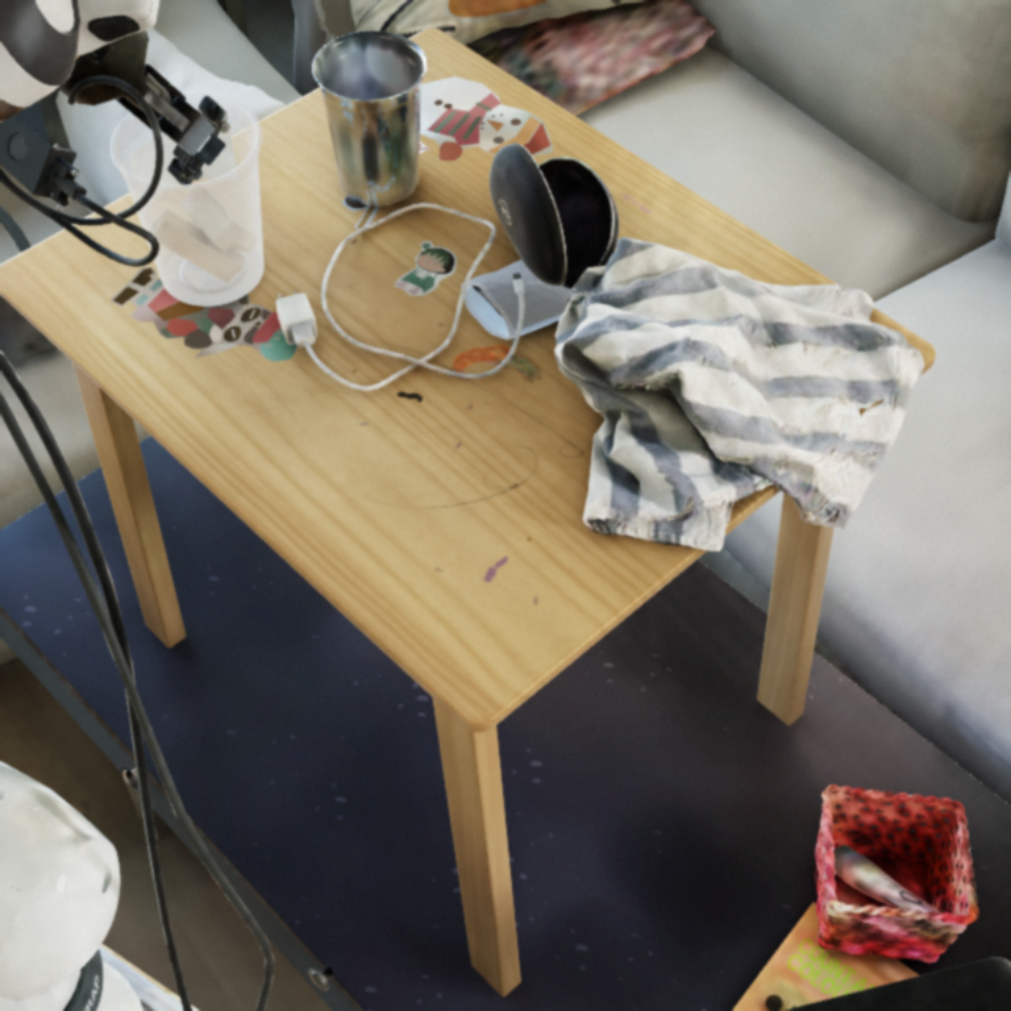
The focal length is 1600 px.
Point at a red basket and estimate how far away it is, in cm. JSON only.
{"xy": [851, 918], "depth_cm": 145.5}
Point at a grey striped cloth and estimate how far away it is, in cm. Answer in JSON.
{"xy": [673, 437], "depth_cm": 118.8}
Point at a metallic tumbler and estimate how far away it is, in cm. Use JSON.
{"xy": [387, 142], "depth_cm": 132.8}
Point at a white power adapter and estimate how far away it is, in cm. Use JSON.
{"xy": [303, 315], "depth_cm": 127.0}
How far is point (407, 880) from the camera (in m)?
1.576
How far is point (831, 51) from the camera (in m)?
2.189
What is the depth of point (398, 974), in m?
1.516
